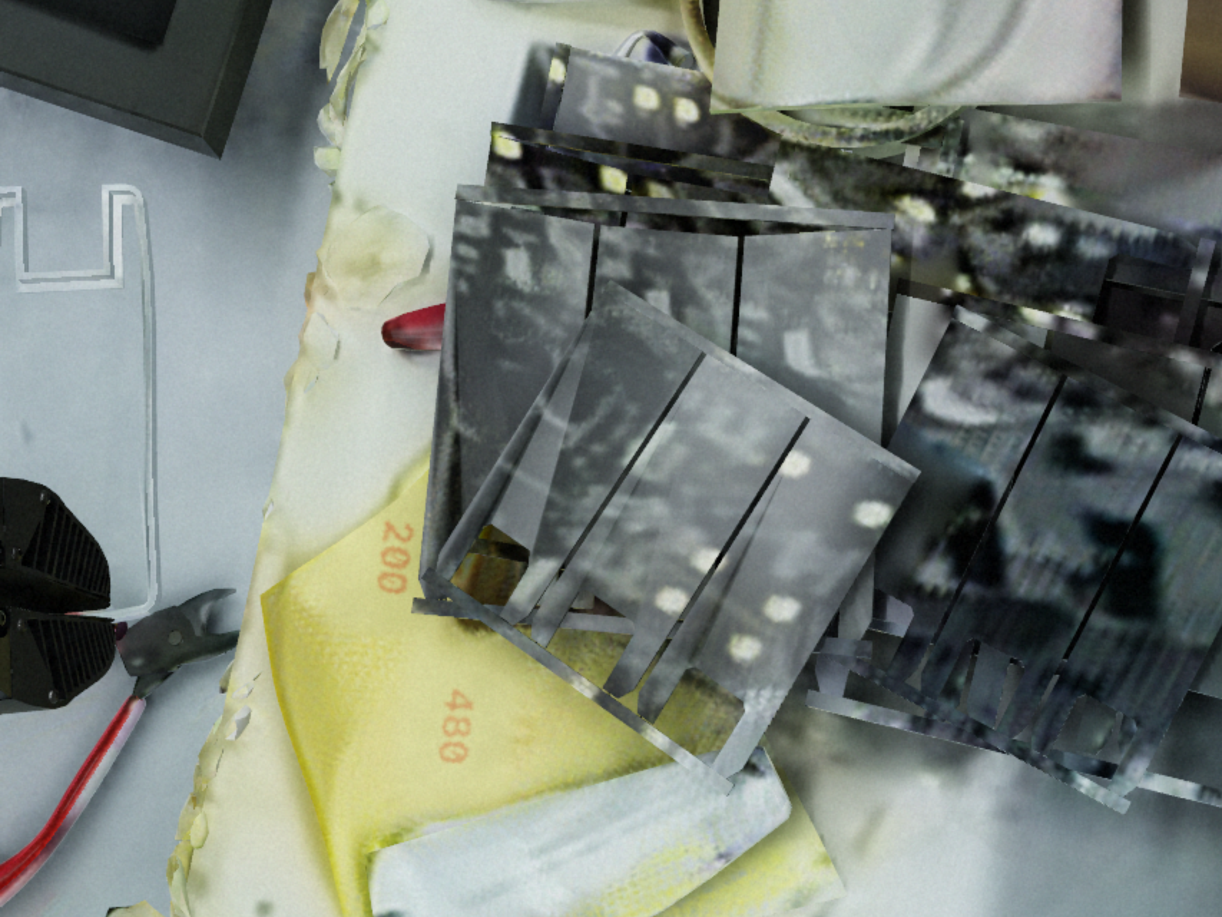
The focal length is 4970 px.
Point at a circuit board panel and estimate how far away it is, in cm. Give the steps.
Location: (1145, 645)
Edge pixels: (958, 726), (1128, 391)
Size in pixels = sqrt((1128 - 958)^2 + (726 - 391)^2) = 376 px
True size: about 9.3 cm
Depth = focal length * true size / size in pixels = 4970 * 9.3 / 376 = 122.9 cm
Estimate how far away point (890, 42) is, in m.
1.26
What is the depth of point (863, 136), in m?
1.27
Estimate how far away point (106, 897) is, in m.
1.34
